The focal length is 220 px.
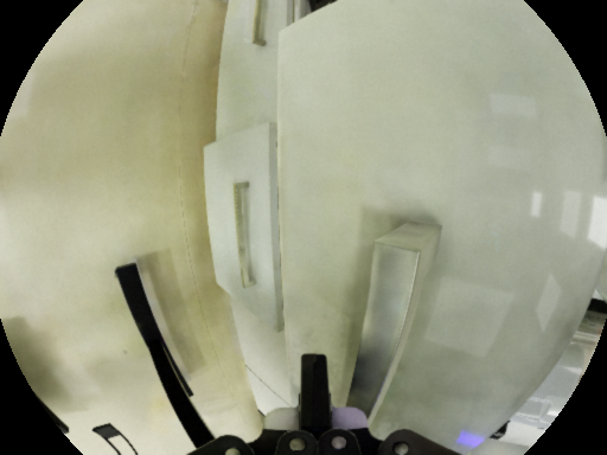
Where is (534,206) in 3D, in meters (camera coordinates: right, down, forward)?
(0.071, -0.006, 0.040)

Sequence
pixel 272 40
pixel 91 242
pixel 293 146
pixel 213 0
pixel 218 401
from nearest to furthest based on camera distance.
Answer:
1. pixel 293 146
2. pixel 272 40
3. pixel 91 242
4. pixel 213 0
5. pixel 218 401

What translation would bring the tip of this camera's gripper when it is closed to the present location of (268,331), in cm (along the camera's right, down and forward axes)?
(-10.7, 24.0, 49.9)

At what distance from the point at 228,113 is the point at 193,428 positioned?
0.783 meters

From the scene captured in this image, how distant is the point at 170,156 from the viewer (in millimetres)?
585

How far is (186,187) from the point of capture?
64.9cm

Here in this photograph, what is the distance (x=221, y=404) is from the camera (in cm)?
85.9

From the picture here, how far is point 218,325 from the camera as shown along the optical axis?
81.7 cm

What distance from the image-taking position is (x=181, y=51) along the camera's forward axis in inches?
19.54

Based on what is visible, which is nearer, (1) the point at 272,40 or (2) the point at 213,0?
(1) the point at 272,40

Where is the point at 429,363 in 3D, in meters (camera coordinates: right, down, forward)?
(0.056, 0.060, 0.073)

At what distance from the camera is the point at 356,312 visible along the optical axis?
0.322ft

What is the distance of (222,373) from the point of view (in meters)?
0.852

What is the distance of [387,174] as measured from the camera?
7.6 cm

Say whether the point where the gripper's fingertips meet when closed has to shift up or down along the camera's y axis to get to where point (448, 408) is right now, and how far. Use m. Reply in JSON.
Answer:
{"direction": "down", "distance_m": 0.025}

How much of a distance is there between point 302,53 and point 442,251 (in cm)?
11.4

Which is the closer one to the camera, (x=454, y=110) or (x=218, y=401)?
(x=454, y=110)

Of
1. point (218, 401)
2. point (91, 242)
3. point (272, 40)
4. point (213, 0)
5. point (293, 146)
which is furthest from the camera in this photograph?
point (218, 401)

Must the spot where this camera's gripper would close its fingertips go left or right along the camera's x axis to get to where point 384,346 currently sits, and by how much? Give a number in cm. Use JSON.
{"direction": "right", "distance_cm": 1.9}

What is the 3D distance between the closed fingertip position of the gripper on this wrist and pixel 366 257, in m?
0.057

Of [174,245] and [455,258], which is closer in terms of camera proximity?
[455,258]

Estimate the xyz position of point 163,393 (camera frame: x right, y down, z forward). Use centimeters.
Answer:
(-62.2, 73.7, 62.1)

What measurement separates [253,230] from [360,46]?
415 mm

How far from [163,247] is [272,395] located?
731 millimetres

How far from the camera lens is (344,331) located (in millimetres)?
106

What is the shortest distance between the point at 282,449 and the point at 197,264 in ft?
2.570

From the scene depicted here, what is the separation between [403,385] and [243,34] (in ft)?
2.408
